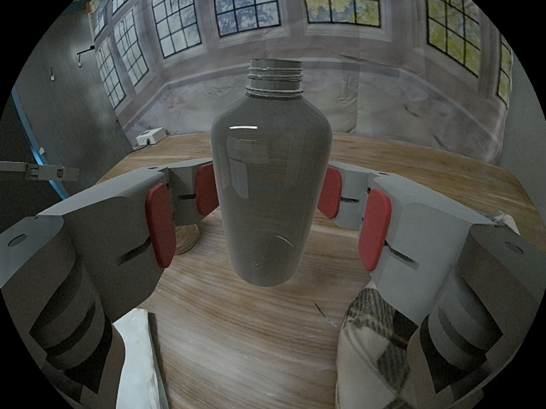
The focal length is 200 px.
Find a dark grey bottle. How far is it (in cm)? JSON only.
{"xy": [273, 184], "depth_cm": 8.6}
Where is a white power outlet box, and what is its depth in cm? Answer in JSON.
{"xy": [155, 134], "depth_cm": 66.8}
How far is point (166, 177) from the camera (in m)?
0.087
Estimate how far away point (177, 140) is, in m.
0.650
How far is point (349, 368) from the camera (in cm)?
12.7
